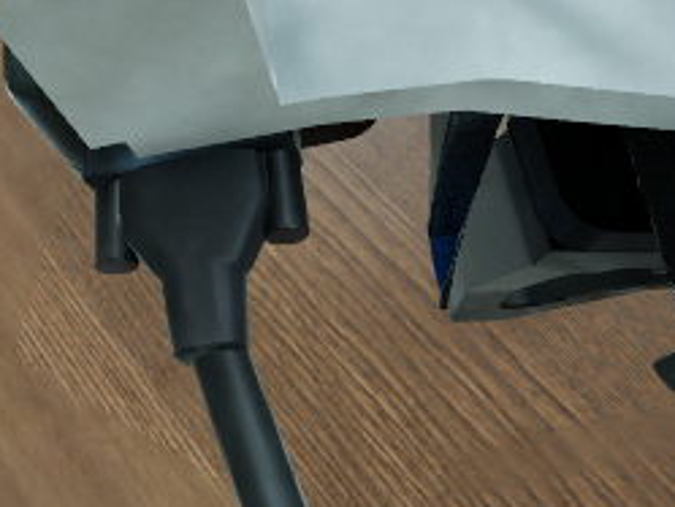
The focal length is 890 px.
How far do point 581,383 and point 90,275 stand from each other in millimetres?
175

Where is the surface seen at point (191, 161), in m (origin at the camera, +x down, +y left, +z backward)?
(-0.009, 0.015, -0.090)

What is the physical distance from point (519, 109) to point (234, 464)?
0.04 metres

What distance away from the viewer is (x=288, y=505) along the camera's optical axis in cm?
7.5

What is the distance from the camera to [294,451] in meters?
0.29

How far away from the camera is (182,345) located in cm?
8.3

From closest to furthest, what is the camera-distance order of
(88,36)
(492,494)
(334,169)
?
(88,36) → (492,494) → (334,169)

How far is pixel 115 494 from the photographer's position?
29.5 centimetres

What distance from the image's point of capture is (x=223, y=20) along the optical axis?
0.07 m

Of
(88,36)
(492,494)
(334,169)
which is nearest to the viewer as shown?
(88,36)

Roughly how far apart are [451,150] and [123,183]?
0.08 metres

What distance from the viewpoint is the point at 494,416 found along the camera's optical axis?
28.5 cm

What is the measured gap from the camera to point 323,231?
1.039ft

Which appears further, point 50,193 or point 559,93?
point 50,193

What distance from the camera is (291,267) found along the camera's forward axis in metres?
0.31

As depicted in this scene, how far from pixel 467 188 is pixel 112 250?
102 mm

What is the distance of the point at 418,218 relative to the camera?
313 mm

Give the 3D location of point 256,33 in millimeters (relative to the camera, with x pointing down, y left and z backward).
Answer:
(-18, 7, -73)

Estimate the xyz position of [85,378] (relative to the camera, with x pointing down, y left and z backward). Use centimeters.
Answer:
(4.5, 9.0, -31.2)

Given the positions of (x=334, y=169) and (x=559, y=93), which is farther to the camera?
(x=334, y=169)

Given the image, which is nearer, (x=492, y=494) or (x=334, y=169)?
(x=492, y=494)

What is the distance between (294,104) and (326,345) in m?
0.22
